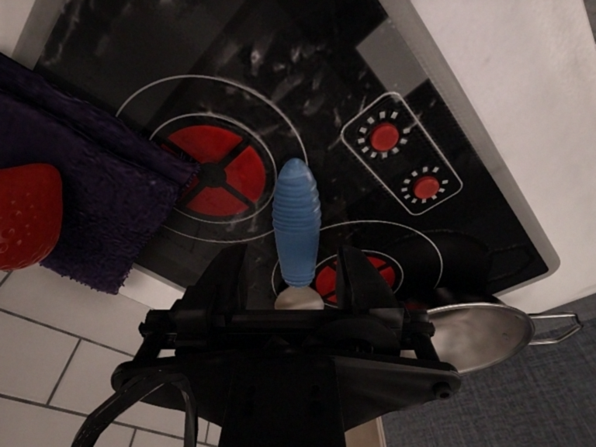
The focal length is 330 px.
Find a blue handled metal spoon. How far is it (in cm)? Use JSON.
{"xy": [299, 222], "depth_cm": 15.2}
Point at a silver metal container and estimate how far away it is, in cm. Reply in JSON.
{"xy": [483, 342], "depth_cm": 23.5}
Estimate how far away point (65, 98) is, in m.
0.124
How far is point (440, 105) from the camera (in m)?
0.133
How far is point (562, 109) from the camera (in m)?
0.138
